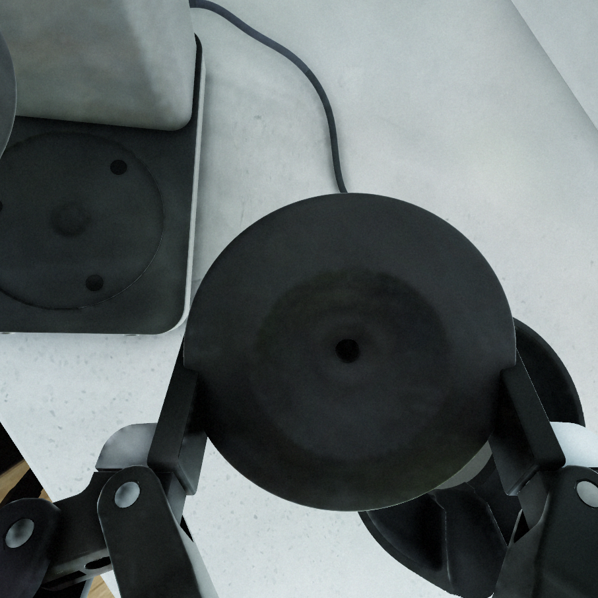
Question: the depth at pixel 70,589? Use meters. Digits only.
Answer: 0.097

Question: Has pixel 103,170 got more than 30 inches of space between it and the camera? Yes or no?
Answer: no

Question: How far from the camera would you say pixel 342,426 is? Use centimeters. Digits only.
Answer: 11.4

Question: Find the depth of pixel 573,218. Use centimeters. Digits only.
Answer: 41.5

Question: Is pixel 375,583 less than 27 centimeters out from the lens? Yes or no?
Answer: no

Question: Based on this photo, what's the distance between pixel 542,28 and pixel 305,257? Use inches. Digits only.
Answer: 19.4

